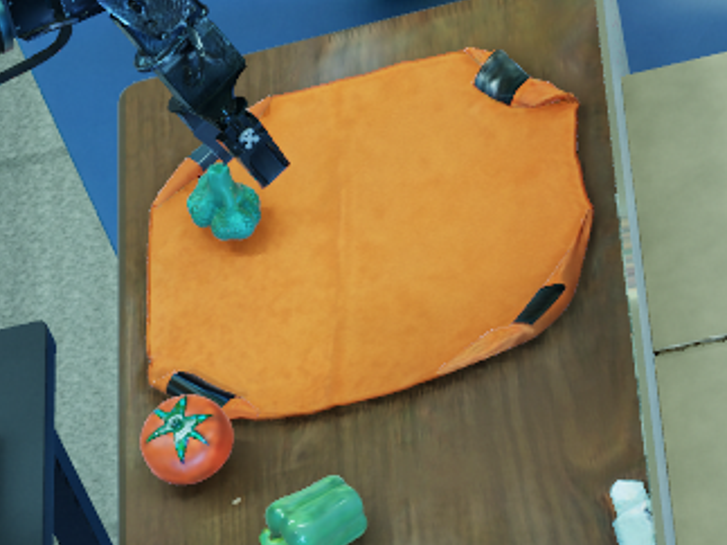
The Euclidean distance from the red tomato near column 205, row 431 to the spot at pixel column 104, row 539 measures 1.4 feet.
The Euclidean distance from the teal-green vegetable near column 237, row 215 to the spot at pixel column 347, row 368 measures 0.5 feet.
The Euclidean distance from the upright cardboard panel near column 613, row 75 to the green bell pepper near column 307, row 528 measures 1.1 feet.
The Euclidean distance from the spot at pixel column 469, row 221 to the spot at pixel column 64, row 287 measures 4.1 feet.
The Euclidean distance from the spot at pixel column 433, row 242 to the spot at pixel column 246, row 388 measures 0.5 feet.
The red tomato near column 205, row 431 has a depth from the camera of 9.1 feet.
